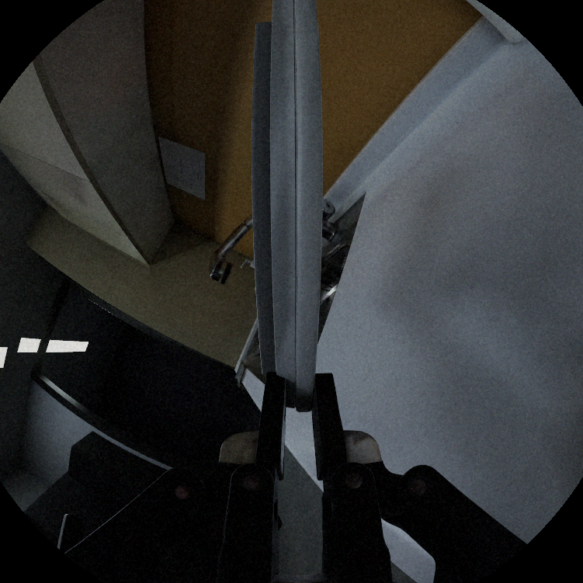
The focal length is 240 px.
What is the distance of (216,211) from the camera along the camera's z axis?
3.336 ft

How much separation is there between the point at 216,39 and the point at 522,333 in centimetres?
67.5

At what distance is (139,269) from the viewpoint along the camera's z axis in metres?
1.151

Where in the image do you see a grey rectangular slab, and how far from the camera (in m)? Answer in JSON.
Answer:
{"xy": [290, 205], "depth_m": 0.061}

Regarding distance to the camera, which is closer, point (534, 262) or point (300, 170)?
point (300, 170)

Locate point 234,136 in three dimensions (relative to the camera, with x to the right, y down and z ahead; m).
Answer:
(-0.166, -0.449, 0.576)

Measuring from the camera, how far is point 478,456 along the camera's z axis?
8.0 centimetres

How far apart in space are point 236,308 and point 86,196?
0.929 metres

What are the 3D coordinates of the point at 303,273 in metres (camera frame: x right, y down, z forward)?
(0.003, -0.005, 0.065)

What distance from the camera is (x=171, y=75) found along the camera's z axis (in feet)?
1.286

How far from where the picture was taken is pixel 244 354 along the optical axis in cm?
115.3

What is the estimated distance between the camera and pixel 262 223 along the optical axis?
3.10 inches

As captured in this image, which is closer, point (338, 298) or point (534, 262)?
point (534, 262)

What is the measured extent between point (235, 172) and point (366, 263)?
2.016ft

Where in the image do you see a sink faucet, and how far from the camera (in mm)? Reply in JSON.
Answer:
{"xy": [216, 274], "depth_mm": 562}

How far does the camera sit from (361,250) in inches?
14.80

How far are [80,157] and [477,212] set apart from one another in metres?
0.759

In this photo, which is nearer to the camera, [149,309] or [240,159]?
[240,159]

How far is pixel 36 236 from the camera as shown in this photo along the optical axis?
92.0 cm
